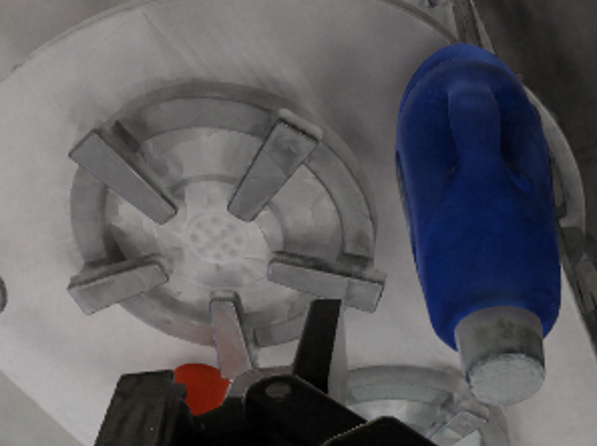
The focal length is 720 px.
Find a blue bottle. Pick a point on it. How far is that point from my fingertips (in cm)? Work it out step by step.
Where the fingertips would meet: pixel (521, 309), depth ≈ 17.2 cm
Blue bottle: pixel (493, 155), depth ≈ 18.8 cm
Forward = object depth − fingertip depth = 18.8 − 17.2 = 1.6 cm
Right of the fingertips ≈ -0.4 cm
Down from the fingertips ≈ -4.1 cm
Total distance = √(forward² + right² + down²) = √(1.6² + (-0.4)² + (-4.1)²) = 4.4 cm
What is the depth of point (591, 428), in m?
0.40
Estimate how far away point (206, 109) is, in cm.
24.9
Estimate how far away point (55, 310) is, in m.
0.33
